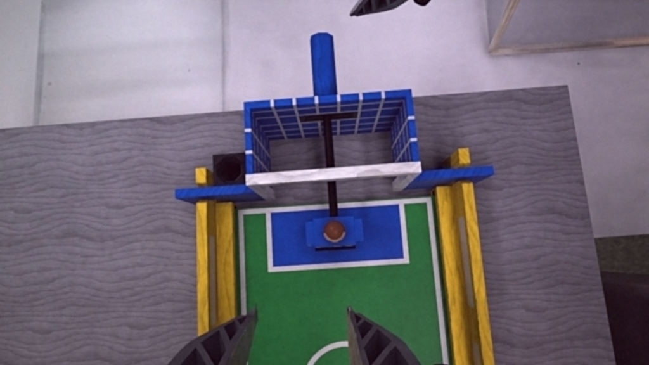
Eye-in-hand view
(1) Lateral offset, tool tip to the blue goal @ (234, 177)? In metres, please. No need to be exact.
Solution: 0.05 metres left.
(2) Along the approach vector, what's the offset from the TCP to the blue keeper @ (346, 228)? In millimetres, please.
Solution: Around 66 millimetres.
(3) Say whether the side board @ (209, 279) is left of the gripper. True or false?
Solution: True.
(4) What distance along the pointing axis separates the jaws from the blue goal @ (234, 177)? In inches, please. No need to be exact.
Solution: Around 5 inches.
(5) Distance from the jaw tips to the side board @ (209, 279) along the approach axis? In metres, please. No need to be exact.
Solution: Around 0.07 metres.
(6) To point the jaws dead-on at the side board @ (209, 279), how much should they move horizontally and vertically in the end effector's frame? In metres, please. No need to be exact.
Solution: 0.06 metres left, 0.03 metres down.
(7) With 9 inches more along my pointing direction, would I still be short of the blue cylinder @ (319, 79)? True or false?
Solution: False.
